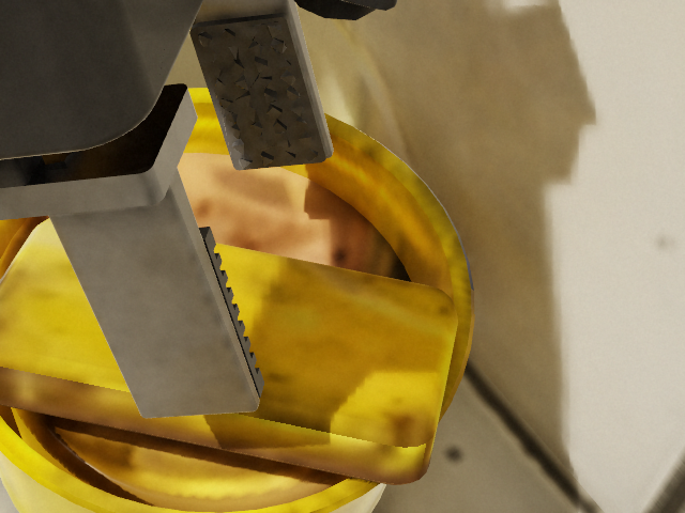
How far away from the viewer does the spot at pixel (518, 395) sit? -> about 0.43 meters
distance camera the spot at pixel (238, 233) -> about 0.41 meters
Okay, the spot at pixel (684, 197) versus the spot at pixel (355, 157): which one's closer to the camera? -> the spot at pixel (684, 197)
Please tell me the depth of the spot at pixel (668, 494) as seen from the camera. -> about 0.39 meters
Need to know the nearer one: the spot at pixel (80, 51) or the spot at pixel (49, 241). -> the spot at pixel (80, 51)
